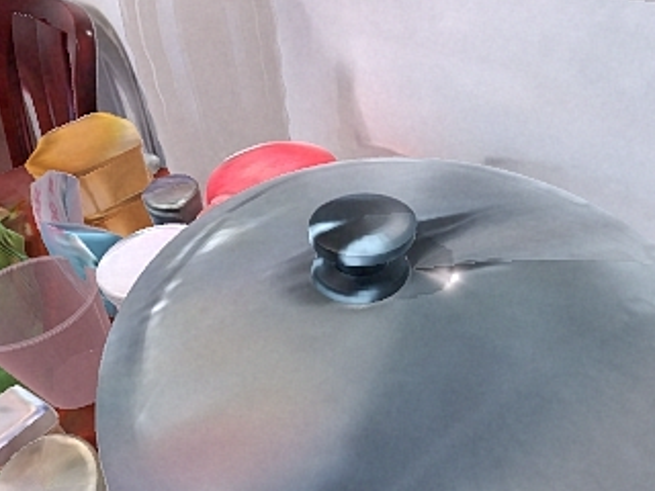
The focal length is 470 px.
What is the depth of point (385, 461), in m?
0.159
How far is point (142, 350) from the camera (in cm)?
21.0
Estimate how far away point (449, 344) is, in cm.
18.9
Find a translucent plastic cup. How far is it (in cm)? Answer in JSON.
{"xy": [70, 334], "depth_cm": 32.9}
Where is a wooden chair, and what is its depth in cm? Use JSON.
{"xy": [54, 78], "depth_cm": 80.8}
